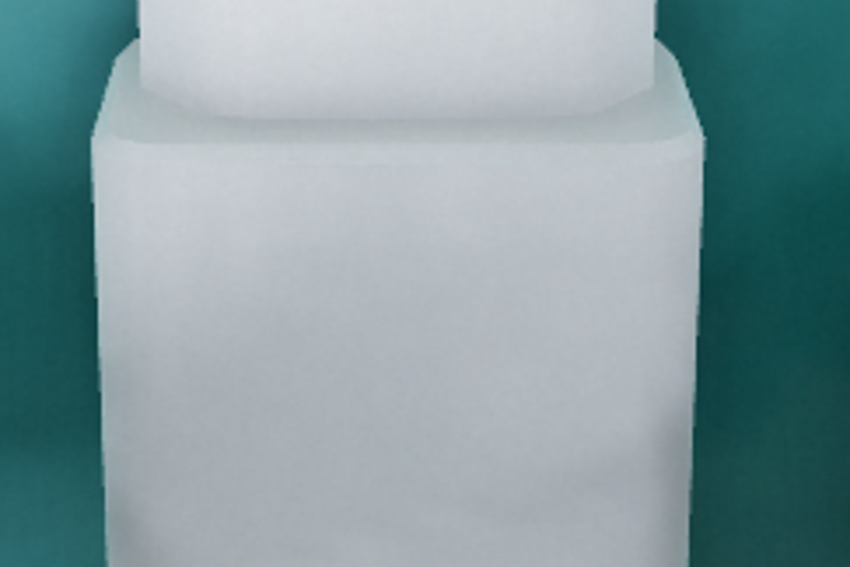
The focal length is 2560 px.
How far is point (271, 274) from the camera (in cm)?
16.1
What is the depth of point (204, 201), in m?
0.159
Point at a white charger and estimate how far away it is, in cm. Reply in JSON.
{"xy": [386, 306], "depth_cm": 16.2}
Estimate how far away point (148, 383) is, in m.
0.163
